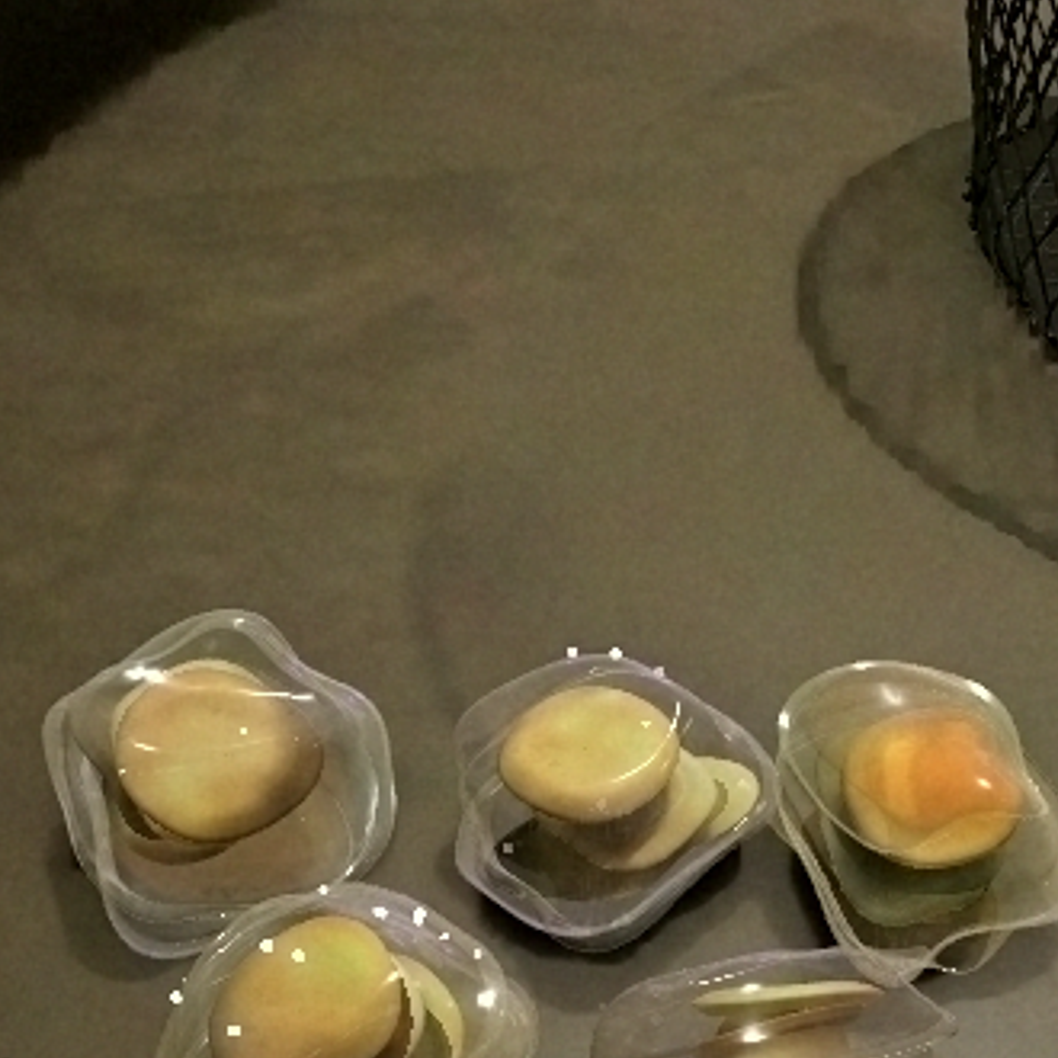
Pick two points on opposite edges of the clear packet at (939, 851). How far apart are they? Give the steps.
True span ≈ 4.5 cm
Opposite edges: (836, 667), (995, 951)
Span in pixels = √((995 − 836)² + (951 − 667)²) = 325 px
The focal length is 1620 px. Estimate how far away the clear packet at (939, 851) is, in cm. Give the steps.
Depth = focal length × true span ÷ span in pixels = 1620 × 4.5 ÷ 325 = 22.4 cm
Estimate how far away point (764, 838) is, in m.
0.246
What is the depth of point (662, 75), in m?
0.397
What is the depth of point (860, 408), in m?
0.313
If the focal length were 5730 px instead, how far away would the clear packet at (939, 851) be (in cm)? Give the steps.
Depth = focal length × true span ÷ span in pixels = 5730 × 4.5 ÷ 325 = 79.3 cm
